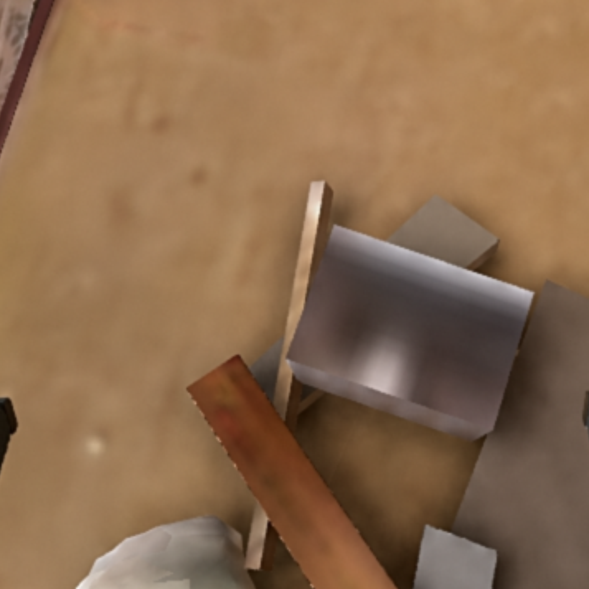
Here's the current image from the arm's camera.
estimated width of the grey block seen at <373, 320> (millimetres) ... 51
